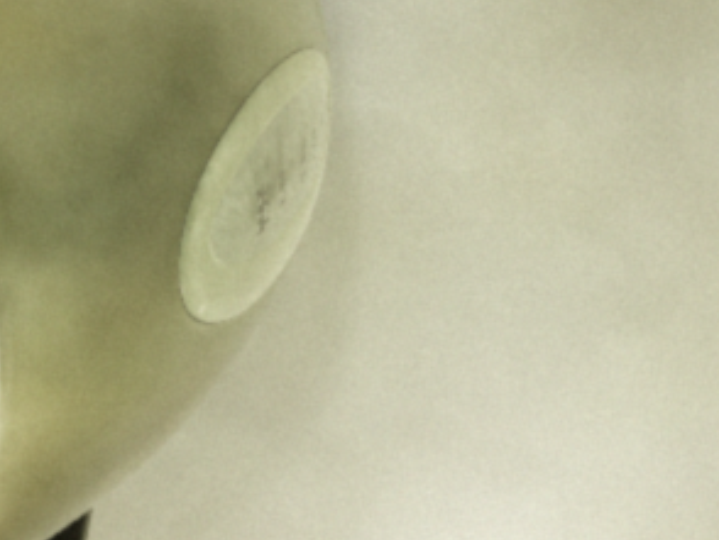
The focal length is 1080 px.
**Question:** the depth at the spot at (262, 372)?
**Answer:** The spot at (262, 372) sits about 34.8 centimetres away.

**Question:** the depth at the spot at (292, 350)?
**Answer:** The spot at (292, 350) sits about 34.5 centimetres away.

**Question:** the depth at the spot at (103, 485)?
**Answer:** The spot at (103, 485) sits about 17.2 centimetres away.

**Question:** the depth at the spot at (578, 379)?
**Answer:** The spot at (578, 379) sits about 34.8 centimetres away.

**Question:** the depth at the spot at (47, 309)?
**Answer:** The spot at (47, 309) sits about 13.7 centimetres away.

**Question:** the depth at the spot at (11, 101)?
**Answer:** The spot at (11, 101) sits about 13.6 centimetres away.

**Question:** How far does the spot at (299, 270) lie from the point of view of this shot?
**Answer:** I'd say 33.5 centimetres.

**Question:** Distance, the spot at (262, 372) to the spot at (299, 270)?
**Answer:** That's roughly 3.8 centimetres.

